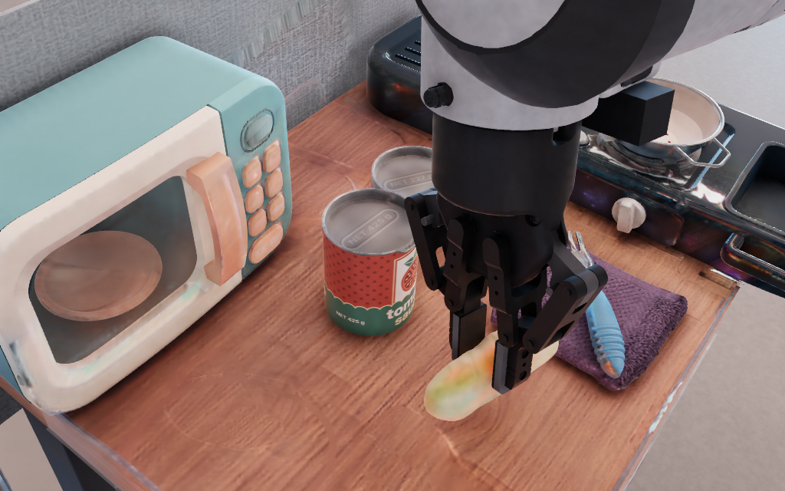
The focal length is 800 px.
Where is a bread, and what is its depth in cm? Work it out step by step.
Pixel: (456, 397)
Opposite edges: (454, 359), (485, 403)
Apparent size = sqrt((485 - 454)^2 + (403 - 359)^2) = 54 px
Actual size: about 3.2 cm
Distance = focal length * actual size / apparent size = 800 * 3.2 / 54 = 47.4 cm
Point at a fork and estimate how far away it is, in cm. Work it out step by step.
Pixel: (612, 349)
Opposite edges: (591, 340), (620, 330)
Apparent size = sqrt((620 - 591)^2 + (340 - 330)^2) = 31 px
Actual size: about 2.2 cm
Distance = focal length * actual size / apparent size = 800 * 2.2 / 31 = 56.8 cm
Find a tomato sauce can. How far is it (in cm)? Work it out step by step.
Pixel: (382, 239)
Opposite edges: (367, 188), (373, 335)
Apparent size = sqrt((373 - 367)^2 + (335 - 188)^2) = 147 px
Actual size: about 10.3 cm
Distance = focal length * actual size / apparent size = 800 * 10.3 / 147 = 56.1 cm
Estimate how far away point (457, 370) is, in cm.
46.7
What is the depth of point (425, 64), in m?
0.379
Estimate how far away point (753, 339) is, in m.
1.515
